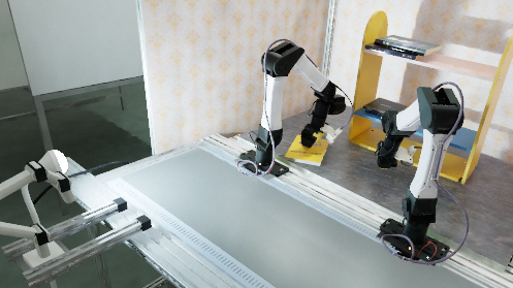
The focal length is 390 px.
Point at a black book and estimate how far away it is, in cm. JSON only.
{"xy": [386, 39], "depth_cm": 148.5}
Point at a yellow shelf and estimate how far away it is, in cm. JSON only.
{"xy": [472, 141], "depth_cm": 146.4}
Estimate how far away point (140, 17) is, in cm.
121.4
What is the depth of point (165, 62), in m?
1.327
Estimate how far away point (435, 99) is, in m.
0.989
